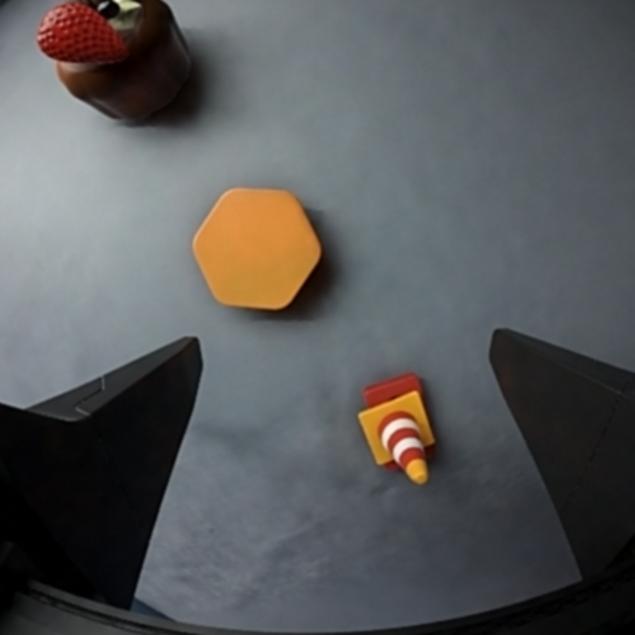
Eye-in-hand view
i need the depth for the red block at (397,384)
162 mm
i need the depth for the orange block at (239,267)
145 mm
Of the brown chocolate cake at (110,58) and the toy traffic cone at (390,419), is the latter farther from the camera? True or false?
true
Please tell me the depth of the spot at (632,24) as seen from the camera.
138 mm
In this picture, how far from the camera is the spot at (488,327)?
166 mm
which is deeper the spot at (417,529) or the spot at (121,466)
the spot at (417,529)
